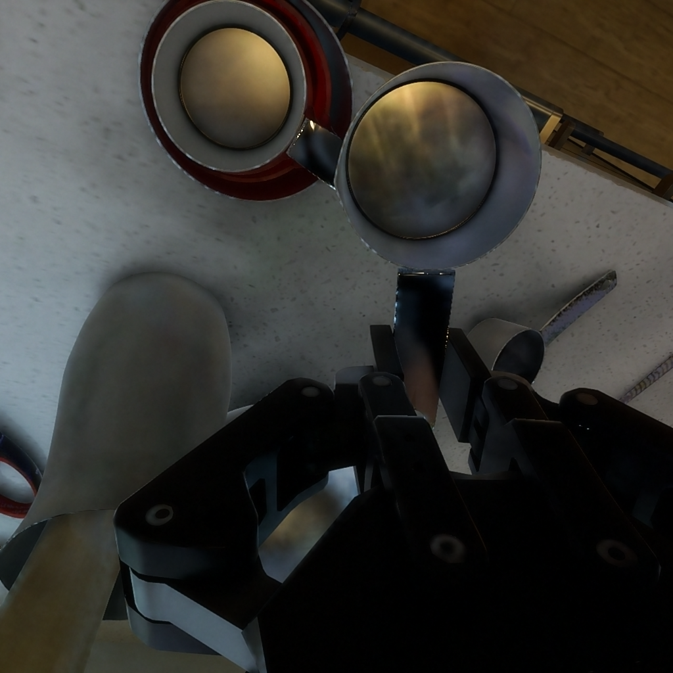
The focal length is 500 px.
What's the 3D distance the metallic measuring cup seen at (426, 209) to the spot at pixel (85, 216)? approximately 19.1 centimetres
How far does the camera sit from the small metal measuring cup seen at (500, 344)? approximately 31.9 centimetres
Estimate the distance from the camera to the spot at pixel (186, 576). approximately 8.0 centimetres
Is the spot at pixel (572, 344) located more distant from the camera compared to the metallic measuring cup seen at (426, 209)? yes
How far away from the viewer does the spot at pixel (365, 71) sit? approximately 24.5 centimetres
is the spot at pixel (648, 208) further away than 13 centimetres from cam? yes
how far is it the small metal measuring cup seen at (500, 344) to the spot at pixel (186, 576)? approximately 27.3 centimetres
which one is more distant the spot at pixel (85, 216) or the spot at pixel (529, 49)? the spot at pixel (529, 49)
